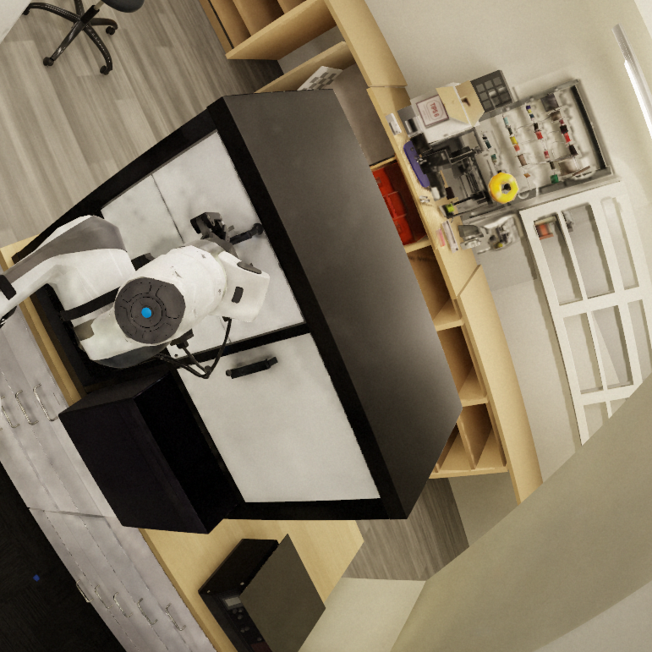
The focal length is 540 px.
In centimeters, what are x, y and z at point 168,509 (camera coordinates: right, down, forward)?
(-32.9, 39.2, 107.9)

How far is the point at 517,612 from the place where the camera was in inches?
43.39

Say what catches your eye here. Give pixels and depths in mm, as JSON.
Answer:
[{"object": "dark gray panel", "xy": [294, 606], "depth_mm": 1481}, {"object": "counter drawer", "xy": [116, 590], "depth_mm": 1595}]

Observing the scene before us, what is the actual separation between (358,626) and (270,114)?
5.883 feet

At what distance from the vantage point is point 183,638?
1.519 m

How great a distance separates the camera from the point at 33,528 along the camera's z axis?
5.922 feet

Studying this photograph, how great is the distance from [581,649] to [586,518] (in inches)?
13.68

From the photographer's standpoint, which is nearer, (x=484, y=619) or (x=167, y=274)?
(x=167, y=274)

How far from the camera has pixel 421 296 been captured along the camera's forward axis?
117.0 centimetres

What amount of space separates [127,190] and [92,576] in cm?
144.7

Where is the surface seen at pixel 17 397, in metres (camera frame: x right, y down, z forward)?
(-0.861, 0.199, 1.343)

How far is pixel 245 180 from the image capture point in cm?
80.0

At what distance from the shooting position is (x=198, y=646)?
1494mm

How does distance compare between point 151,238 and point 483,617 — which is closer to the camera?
point 151,238

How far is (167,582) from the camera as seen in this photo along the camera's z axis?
1.395 m

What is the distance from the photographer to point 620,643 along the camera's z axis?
803mm

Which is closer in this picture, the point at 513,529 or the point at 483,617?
the point at 483,617

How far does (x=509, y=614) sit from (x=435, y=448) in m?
0.492
